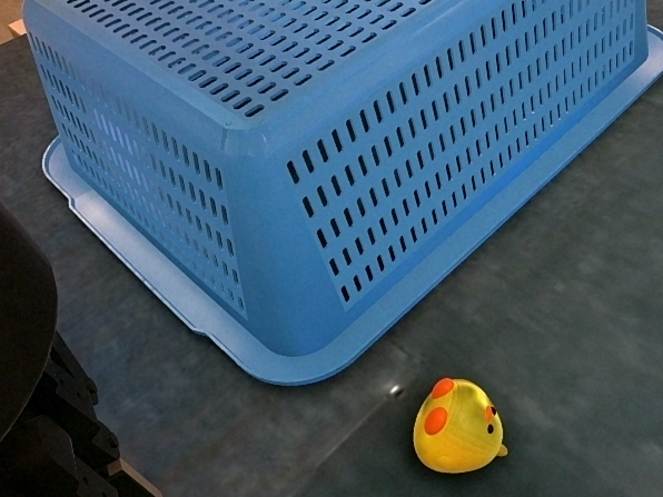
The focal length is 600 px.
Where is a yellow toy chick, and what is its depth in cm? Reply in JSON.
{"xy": [455, 409], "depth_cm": 22.0}
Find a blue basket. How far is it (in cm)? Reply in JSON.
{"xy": [304, 298], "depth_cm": 25.8}
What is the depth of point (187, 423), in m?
0.26
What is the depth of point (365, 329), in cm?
28.2
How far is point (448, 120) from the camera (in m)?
0.28
